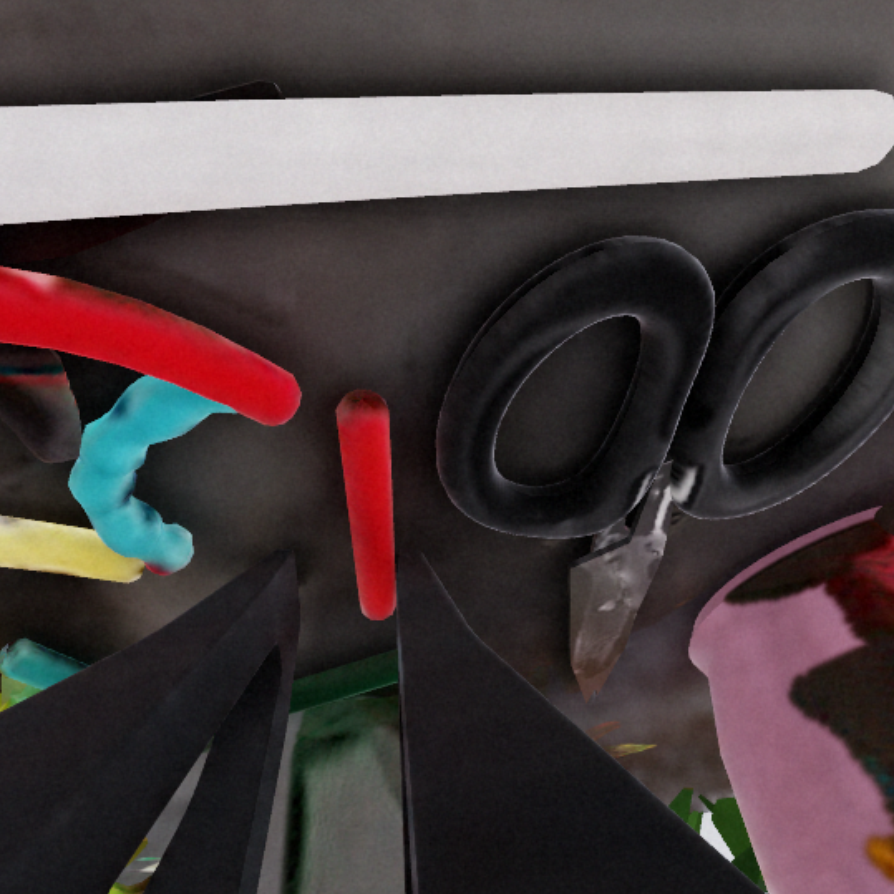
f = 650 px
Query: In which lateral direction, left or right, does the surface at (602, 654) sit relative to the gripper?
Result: Right
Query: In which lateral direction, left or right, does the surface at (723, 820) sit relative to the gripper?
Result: Right
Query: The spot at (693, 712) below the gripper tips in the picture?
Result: Yes
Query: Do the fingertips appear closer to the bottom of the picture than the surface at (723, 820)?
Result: No
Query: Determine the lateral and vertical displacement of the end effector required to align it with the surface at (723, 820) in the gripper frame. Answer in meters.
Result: Right 0.119 meters, down 0.156 meters
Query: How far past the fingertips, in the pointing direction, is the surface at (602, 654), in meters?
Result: Approx. 0.023 meters
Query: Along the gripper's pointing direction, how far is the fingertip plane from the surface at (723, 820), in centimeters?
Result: Approx. 6.1 centimeters
